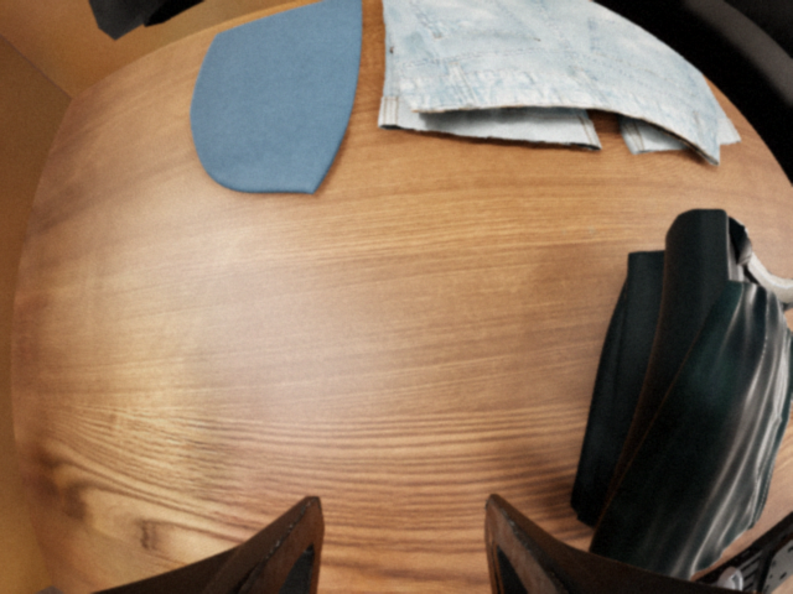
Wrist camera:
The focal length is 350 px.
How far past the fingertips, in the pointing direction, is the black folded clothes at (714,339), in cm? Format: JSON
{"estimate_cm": 5.4}
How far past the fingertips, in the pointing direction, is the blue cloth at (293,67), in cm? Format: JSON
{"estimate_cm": 25.6}
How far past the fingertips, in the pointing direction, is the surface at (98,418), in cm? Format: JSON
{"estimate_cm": 15.1}
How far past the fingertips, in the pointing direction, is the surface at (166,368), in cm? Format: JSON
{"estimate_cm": 16.6}
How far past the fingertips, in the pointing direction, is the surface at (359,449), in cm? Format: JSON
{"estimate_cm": 14.1}
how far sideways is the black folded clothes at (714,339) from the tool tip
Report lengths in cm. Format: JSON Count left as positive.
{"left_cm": -16.4}
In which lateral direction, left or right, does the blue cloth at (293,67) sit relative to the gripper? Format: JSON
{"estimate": "left"}
